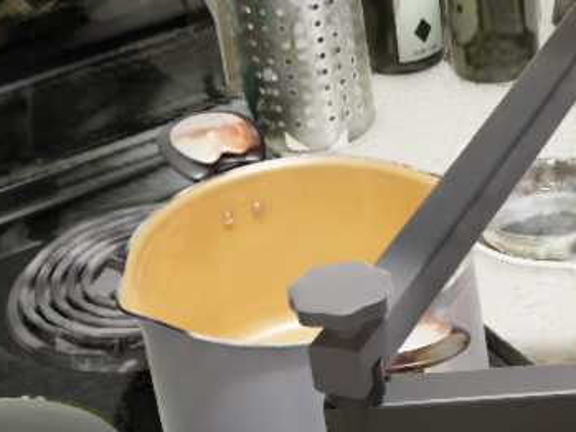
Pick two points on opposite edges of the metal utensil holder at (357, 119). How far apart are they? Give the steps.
Actual size: about 11.6 cm
Edges: (238, 73), (367, 56)
Size in pixels = sqrt((367 - 238)^2 + (73 - 56)^2) = 130 px
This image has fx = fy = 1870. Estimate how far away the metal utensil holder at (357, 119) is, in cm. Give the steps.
Distance from the camera = focal length * actual size / size in pixels = 1870 * 11.6 / 130 = 166.9 cm
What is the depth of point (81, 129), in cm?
159.5
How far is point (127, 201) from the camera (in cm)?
156.5
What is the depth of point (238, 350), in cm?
111.9
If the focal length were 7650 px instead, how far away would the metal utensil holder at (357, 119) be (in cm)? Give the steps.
Distance from the camera = focal length * actual size / size in pixels = 7650 * 11.6 / 130 = 682.6 cm
